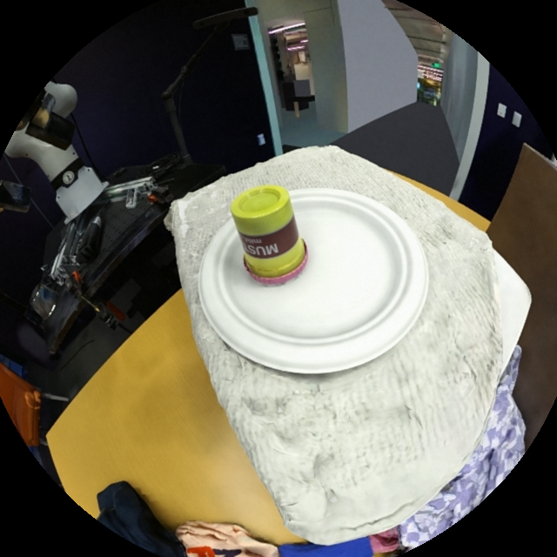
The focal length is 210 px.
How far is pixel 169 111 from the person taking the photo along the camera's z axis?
39.8 centimetres

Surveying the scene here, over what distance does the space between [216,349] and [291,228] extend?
8.8 centimetres

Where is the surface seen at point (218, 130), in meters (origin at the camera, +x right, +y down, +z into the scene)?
(-0.513, -1.269, 1.429)

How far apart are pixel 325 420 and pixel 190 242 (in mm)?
184

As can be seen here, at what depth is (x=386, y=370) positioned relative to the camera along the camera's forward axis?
95 millimetres

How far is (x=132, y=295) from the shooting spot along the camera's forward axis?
137.6 centimetres

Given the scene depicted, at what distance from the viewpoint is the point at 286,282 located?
15.1 cm

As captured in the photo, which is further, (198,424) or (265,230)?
(198,424)

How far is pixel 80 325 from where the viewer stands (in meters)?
1.20

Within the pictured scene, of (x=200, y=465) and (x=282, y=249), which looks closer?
(x=282, y=249)

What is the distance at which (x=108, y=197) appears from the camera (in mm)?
480

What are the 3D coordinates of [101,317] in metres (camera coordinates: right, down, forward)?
(-0.343, 0.075, 0.296)

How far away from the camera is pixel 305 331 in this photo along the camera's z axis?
0.12m

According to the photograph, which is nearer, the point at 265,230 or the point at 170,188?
the point at 265,230

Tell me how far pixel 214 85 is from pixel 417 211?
6.203 feet

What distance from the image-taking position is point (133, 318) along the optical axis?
1.25m

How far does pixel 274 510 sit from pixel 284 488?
0.643 feet
